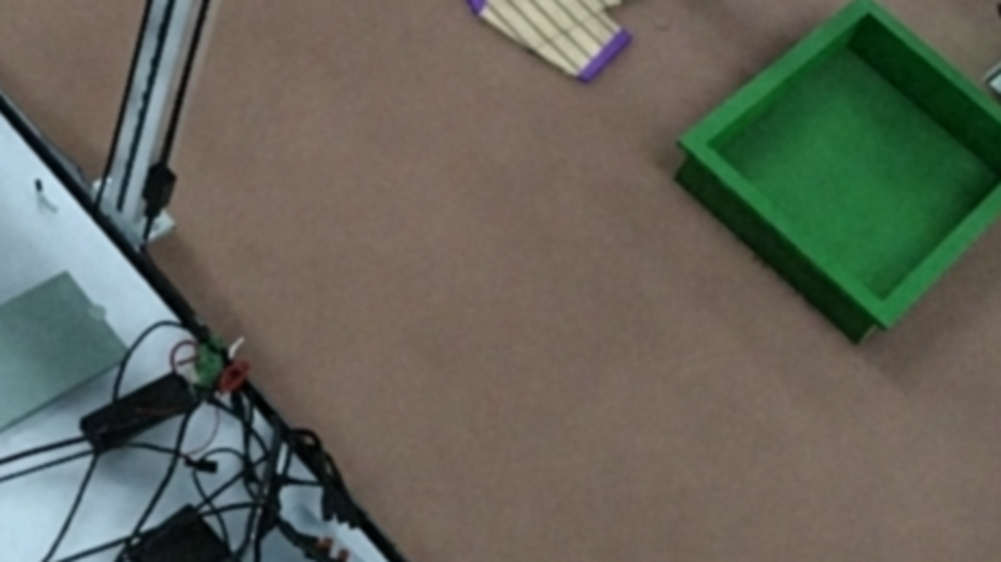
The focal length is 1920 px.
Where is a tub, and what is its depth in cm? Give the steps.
Pixel: (844, 184)
Endpoints: (766, 71), (957, 256)
Apparent span = sqrt((957 - 766)**2 + (256 - 71)**2) = 266 px
Physical span ~ 28.6 cm
Depth = focal length * physical span / apparent span = 1920 * 28.6 / 266 = 206.4 cm
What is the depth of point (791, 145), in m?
2.153
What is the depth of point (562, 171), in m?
2.038
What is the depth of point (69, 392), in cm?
170.8
